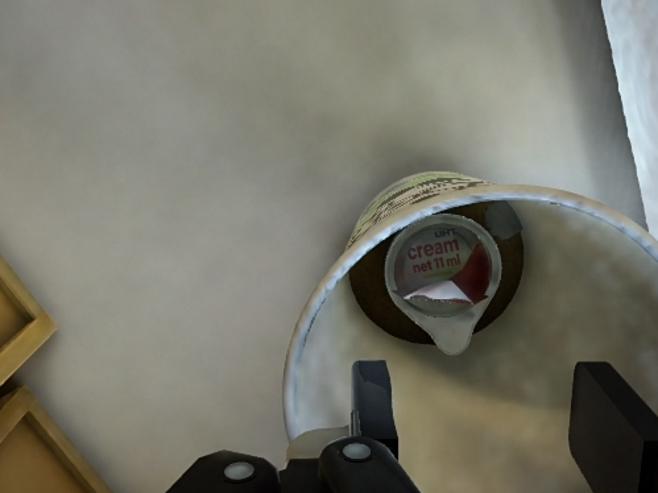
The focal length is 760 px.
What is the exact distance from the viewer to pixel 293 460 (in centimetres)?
12.7

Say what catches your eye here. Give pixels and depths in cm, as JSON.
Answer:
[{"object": "small creamer cup", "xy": [452, 248], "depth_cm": 23.8}]

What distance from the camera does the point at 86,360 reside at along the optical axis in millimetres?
277

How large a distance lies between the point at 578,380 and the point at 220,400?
15.4cm

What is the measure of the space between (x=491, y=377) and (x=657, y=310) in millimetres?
78

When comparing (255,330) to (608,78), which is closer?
(608,78)

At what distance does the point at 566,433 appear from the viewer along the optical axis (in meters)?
0.195

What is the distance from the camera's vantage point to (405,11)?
245mm

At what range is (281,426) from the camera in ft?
0.928

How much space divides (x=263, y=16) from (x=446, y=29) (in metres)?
0.059

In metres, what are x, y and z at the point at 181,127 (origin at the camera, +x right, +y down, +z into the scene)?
(-0.049, -0.040, 0.255)

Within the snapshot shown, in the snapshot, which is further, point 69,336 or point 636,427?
point 69,336

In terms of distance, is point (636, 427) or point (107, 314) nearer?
point (636, 427)

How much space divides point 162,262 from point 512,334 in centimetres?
12.2

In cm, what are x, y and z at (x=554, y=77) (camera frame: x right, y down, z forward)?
(7.4, -5.5, 25.0)

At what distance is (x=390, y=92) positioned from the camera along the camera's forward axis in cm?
25.2

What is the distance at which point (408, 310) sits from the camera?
23.7 cm

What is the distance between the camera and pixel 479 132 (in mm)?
255
